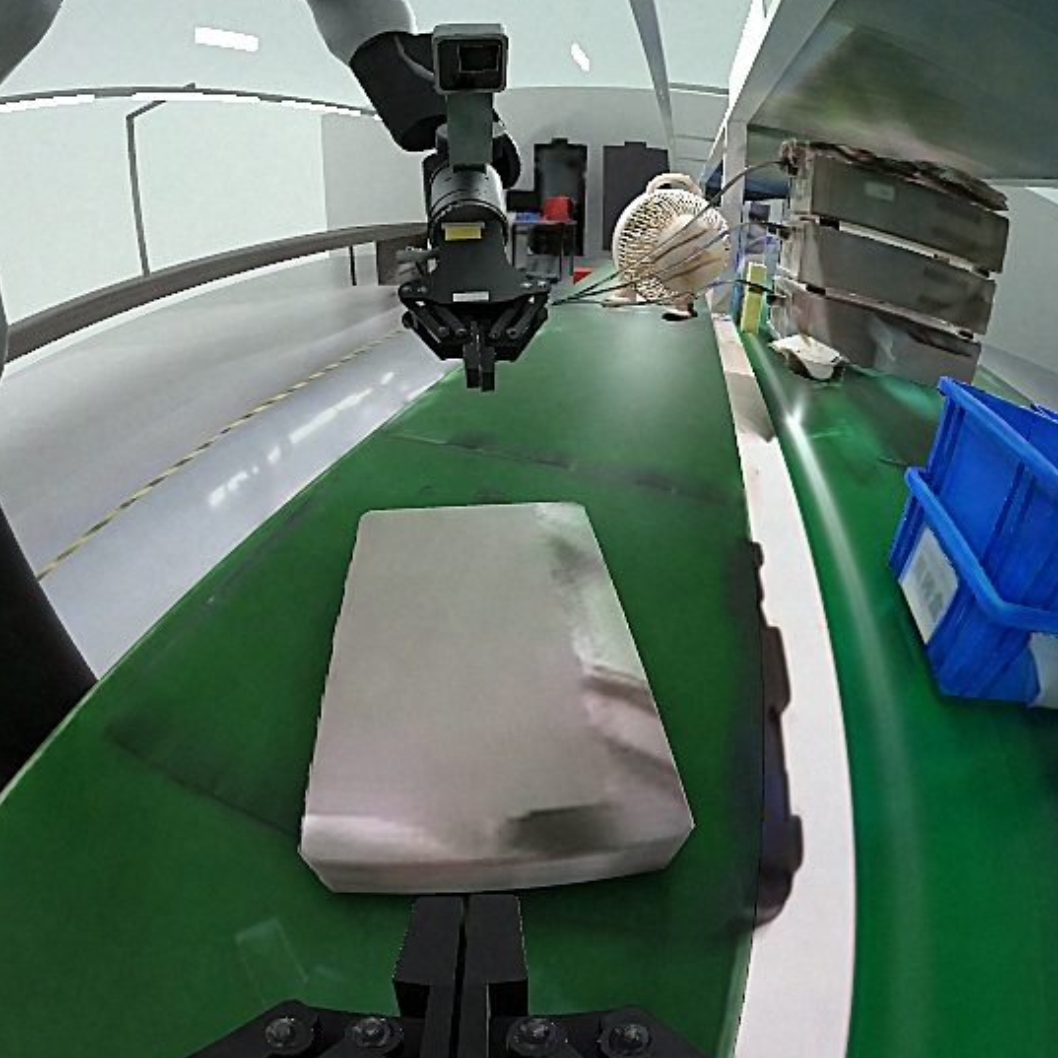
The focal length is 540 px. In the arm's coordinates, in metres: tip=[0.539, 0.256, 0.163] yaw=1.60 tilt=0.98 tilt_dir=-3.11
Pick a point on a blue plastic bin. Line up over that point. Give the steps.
Blue plastic bin: pixel (988, 647)
Spot straight below the gripper: (483, 979)
Offset right in the picture: about 0.231 m
Offset up in the picture: about 0.086 m
Picture right, in the arm's axes = (cos(yaw), sin(yaw)) = (cos(1.60), sin(1.60)) = (-0.029, 1.000)
Picture up, in the arm's axes = (-sin(yaw), cos(yaw)) = (-1.000, -0.029)
Move = offset right * picture right + offset up * picture up = 0.231 * (-0.029, 1.000) + 0.086 * (-1.000, -0.029) = (-0.093, 0.229) m
Target = tip + move = (0.539, 0.256) + (-0.093, 0.229) = (0.446, 0.485) m
Length of the move = sqrt((-0.093)^2 + 0.229^2) = 0.247 m
Lined up before the move (within 0.02 m)? 0.247 >= 0.02, so no
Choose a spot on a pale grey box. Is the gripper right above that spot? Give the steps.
Pale grey box: pixel (446, 706)
Spot straight below the gripper: (483, 979)
Offset right in the picture: about -0.013 m
Offset up in the picture: about 0.087 m
Picture right, in the arm's axes = (cos(yaw), sin(yaw)) = (cos(1.60), sin(1.60)) = (-0.029, 1.000)
Picture up, in the arm's axes = (-sin(yaw), cos(yaw)) = (-1.000, -0.029)
Move = offset right * picture right + offset up * picture up = -0.013 * (-0.029, 1.000) + 0.087 * (-1.000, -0.029) = (-0.087, -0.016) m
Target = tip + move = (0.539, 0.256) + (-0.087, -0.016) = (0.452, 0.240) m
Length of the move = sqrt((-0.087)^2 + (-0.016)^2) = 0.088 m
Lined up (within 0.02 m)? 0.088 >= 0.02, so no
